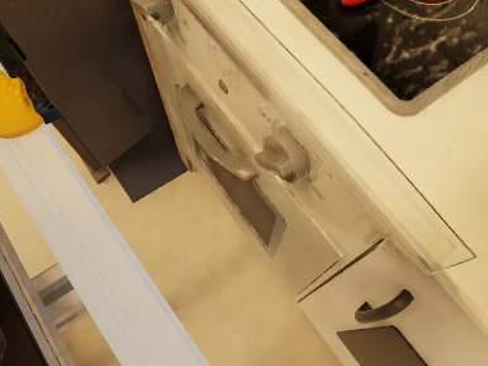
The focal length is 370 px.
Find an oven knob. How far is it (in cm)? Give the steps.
Position in the image: (290, 154)
Endpoints: (262, 138), (303, 179)
Size in pixels = √((303 − 262)² + (179 − 138)²) = 58 px
Real size ≈ 4.1 cm
Depth = focal length × real size ÷ size in pixels = 370 × 4.1 ÷ 58 = 26.2 cm
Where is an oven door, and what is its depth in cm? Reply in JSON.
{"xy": [231, 164], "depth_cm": 35.2}
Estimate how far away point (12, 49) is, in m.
0.17
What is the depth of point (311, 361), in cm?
63.2
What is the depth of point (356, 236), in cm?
25.8
